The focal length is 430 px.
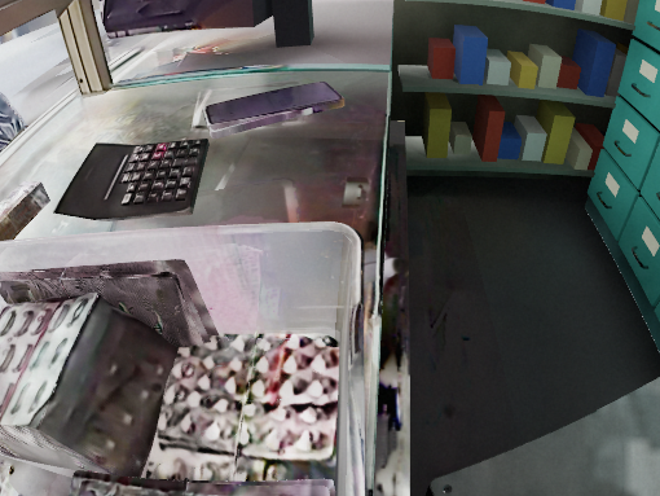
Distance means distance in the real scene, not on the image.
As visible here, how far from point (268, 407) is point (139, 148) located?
35.4cm

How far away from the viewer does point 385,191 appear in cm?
36.6

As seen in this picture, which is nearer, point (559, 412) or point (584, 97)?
point (559, 412)

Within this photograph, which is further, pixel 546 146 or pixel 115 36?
pixel 546 146

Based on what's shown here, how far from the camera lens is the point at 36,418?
150 mm

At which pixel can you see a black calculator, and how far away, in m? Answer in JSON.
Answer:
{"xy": [121, 172], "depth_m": 0.406}

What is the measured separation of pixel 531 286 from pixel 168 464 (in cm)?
126.9

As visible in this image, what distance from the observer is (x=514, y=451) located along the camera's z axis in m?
0.50

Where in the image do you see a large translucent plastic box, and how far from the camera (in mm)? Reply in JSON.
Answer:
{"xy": [306, 257], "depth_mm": 197}

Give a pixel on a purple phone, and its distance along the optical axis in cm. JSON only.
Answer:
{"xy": [218, 113], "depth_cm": 49.9}

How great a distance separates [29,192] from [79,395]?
320 mm

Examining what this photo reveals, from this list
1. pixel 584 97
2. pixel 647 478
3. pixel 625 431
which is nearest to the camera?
pixel 647 478

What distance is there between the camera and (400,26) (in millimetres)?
1332

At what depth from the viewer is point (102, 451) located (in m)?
0.17

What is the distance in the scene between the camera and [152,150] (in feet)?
1.42

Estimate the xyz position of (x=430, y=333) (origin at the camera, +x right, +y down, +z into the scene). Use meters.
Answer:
(0.272, 0.232, 1.143)

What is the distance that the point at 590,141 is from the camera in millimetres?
1369

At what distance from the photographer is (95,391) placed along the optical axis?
0.586 feet

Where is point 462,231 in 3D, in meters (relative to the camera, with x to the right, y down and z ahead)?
(0.457, -0.062, 1.453)

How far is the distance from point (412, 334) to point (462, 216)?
56.7 cm
